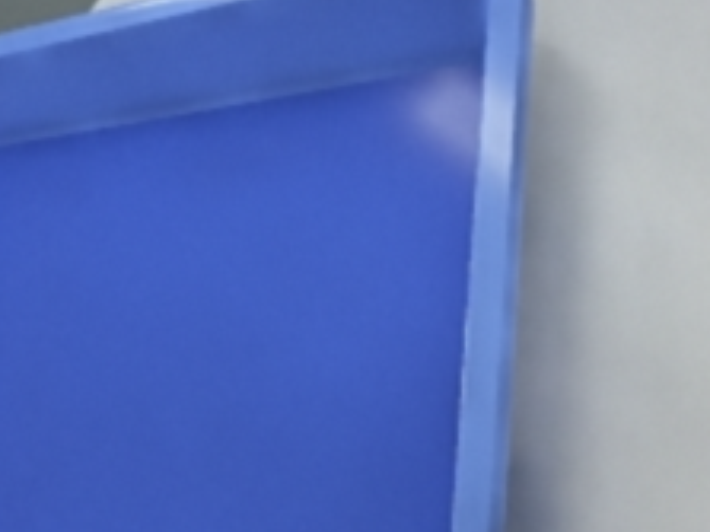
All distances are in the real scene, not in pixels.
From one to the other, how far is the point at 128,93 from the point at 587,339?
0.25 m

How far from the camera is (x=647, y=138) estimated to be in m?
0.30

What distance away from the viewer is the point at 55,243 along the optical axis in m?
0.43

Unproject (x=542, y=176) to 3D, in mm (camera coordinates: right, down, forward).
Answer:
(72, -33, 315)

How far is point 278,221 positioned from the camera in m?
0.37

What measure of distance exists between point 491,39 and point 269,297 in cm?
13.8

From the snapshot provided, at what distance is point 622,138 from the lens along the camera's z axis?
0.994ft

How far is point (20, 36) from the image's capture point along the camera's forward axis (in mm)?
421

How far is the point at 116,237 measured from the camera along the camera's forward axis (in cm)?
41.5

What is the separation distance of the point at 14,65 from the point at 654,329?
0.31m

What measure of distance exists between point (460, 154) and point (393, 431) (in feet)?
0.37

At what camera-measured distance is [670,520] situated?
0.812 ft

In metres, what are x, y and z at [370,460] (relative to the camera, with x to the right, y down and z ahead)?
(0.007, 0.074, 0.308)

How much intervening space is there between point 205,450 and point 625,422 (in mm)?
175

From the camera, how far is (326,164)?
1.198 ft

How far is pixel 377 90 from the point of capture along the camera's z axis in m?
0.36

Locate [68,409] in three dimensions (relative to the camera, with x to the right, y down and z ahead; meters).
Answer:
(-0.127, 0.068, 0.395)
